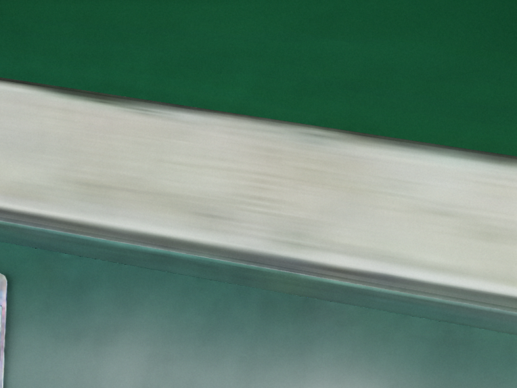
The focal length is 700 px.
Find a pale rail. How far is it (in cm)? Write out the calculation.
Position in the image: (352, 237)
Edges: (160, 249), (182, 105)
Apparent span = sqrt((182 - 160)^2 + (249 - 105)^2) = 146 px
Physical span ≈ 5.0 cm
Depth = focal length * physical span / apparent span = 700 * 5.0 / 146 = 24.0 cm
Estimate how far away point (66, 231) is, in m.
0.240
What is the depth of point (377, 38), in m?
0.243
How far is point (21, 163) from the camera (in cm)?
24.3
